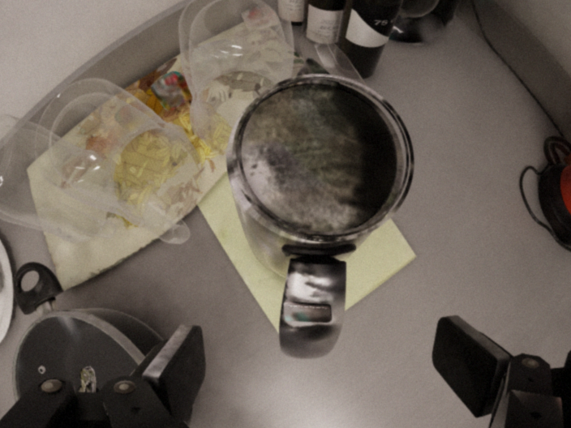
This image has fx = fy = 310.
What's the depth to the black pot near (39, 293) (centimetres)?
approx. 28.6 cm
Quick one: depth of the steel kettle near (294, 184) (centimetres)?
approx. 18.1 cm
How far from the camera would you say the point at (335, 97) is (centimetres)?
approx. 19.5 cm
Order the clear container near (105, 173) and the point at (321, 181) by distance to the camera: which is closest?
the point at (321, 181)
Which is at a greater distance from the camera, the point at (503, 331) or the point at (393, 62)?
the point at (393, 62)
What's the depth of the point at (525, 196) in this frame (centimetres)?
approx. 42.2 cm
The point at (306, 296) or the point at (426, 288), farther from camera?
the point at (426, 288)
